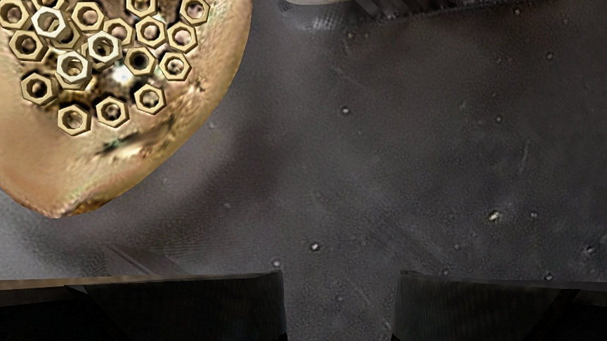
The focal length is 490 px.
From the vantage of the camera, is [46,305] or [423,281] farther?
[423,281]

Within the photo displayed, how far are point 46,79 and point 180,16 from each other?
0.041m

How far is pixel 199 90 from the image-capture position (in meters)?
0.135

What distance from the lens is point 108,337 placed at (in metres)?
0.027

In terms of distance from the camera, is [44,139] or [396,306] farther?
[44,139]

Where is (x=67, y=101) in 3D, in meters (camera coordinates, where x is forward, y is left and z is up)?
(0.147, 0.068, 0.020)

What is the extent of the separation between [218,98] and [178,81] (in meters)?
0.028

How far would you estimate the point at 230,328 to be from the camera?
0.147 feet

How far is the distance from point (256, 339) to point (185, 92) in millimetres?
105

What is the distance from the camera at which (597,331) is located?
0.065ft

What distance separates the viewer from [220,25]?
0.132 m

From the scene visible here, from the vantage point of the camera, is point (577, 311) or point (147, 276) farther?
point (147, 276)

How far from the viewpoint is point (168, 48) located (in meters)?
0.149

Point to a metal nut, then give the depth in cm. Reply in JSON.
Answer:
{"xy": [60, 32], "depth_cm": 13.8}

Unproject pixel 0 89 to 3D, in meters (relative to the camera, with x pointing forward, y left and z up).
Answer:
(0.140, 0.082, 0.022)

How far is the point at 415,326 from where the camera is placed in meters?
0.053

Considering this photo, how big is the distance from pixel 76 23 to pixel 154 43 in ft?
0.068

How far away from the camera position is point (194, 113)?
12.9 cm
